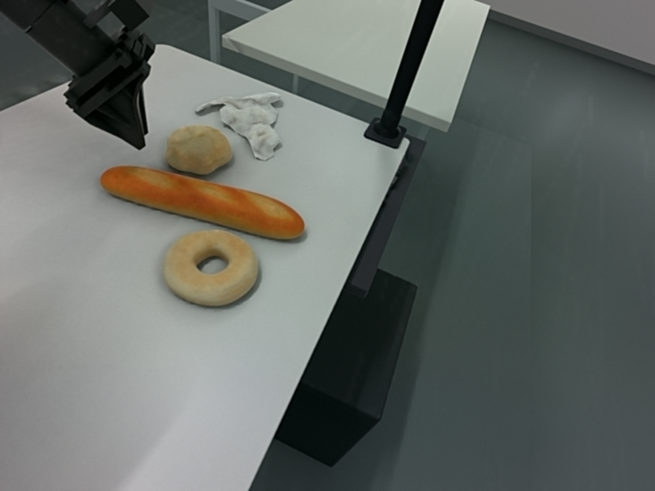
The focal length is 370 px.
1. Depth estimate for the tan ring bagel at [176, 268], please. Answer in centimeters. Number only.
42.1
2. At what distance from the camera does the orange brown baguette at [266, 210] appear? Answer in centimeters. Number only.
49.5
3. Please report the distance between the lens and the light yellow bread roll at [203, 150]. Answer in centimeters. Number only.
55.2
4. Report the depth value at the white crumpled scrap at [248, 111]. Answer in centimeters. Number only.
67.7
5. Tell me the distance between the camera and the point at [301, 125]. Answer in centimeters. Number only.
71.5
